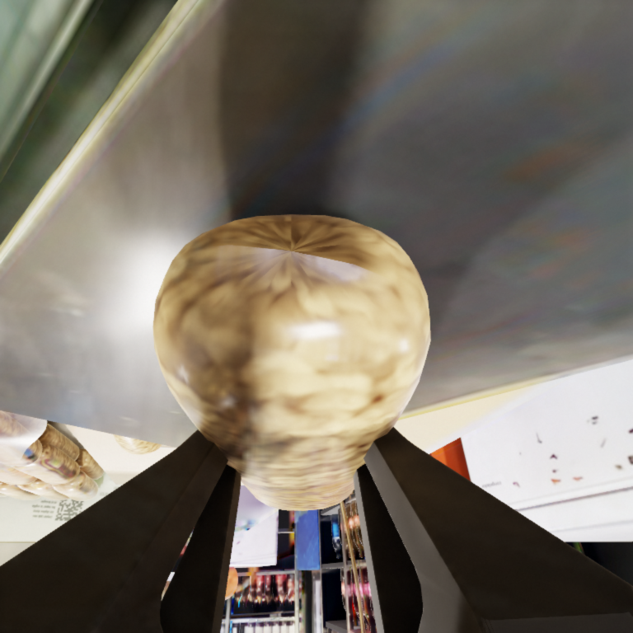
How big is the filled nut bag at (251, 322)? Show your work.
Physical size ≈ 4.6 cm
Opposite edges: (167, 269), (399, 416)
Size in pixels = √((399 - 167)² + (416 - 269)²) = 275 px
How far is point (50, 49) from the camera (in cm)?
7.3
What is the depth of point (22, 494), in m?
0.65
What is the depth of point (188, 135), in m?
0.07
